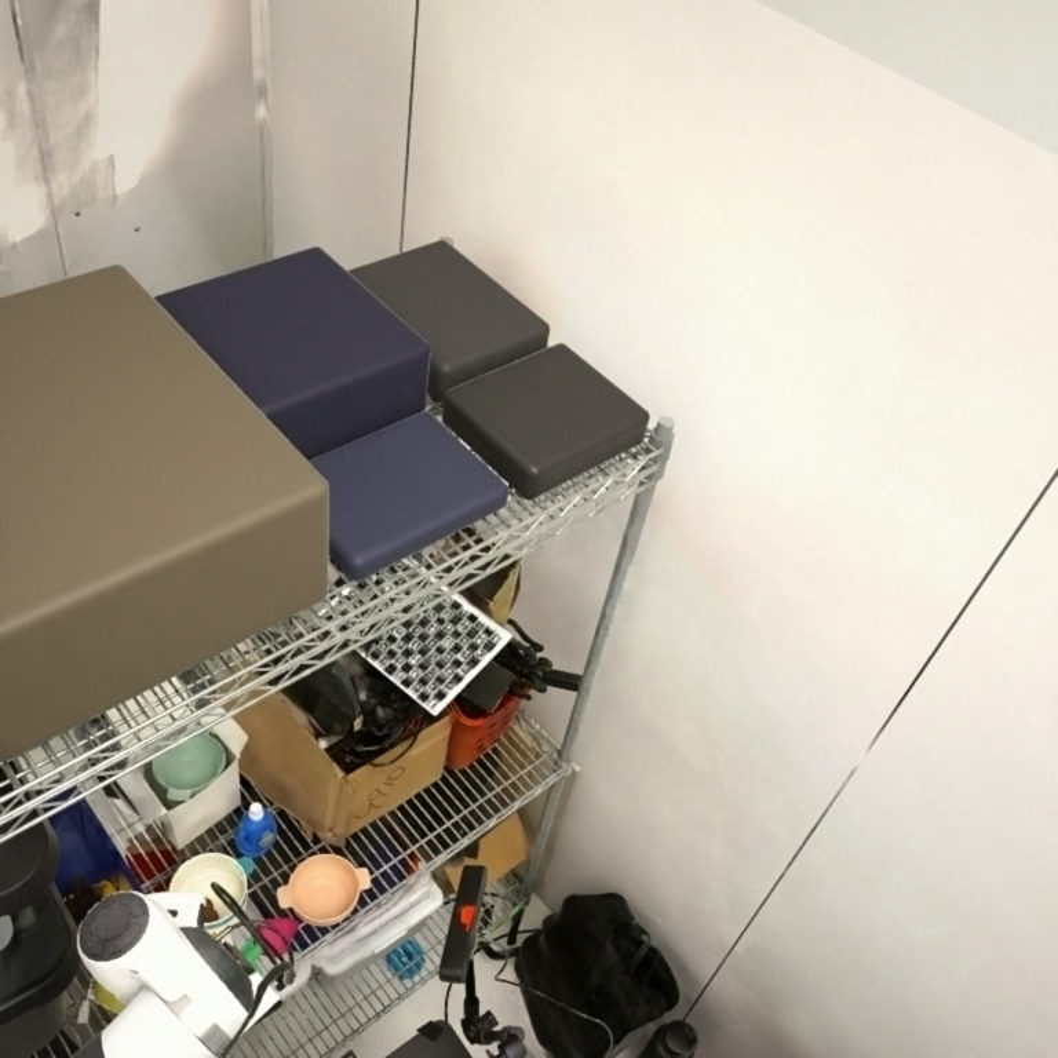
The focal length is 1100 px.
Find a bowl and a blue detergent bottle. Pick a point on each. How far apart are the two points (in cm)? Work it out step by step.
Bowl: at (336, 889), depth ≈ 190.7 cm
Blue detergent bottle: at (263, 824), depth ≈ 187.5 cm
Offset across the image ≈ 17.0 cm
Depth offset = 190.7 − 187.5 = 3.2 cm
Total distance = √(offset across the image² + depth offset²) = √(17.0² + 3.2²) = 17.3 cm
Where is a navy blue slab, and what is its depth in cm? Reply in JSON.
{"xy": [390, 503], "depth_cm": 132.8}
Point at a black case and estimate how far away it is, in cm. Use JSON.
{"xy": [554, 407], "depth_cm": 146.4}
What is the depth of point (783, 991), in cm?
208.3
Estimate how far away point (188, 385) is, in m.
1.199
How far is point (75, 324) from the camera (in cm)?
124.2
